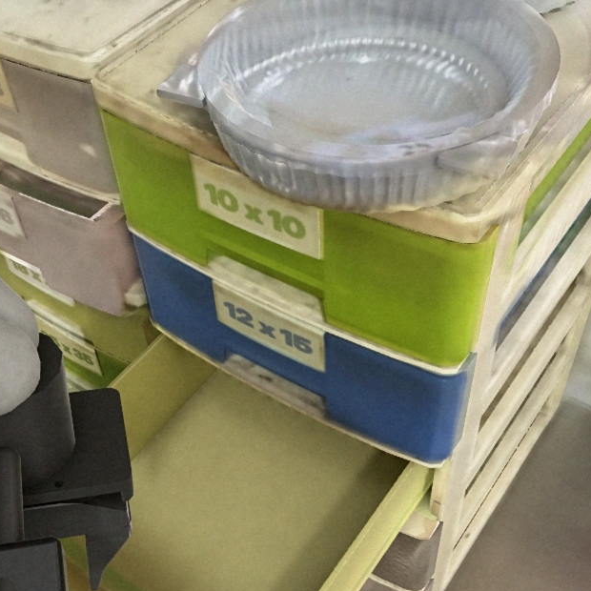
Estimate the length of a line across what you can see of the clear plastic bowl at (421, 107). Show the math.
True size ≈ 16.0 cm
Opposite edges: (197, 107), (546, 107)
Apparent size = 546 - 197 = 349 px
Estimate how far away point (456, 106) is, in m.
0.426
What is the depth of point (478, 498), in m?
0.727
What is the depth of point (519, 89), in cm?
39.3
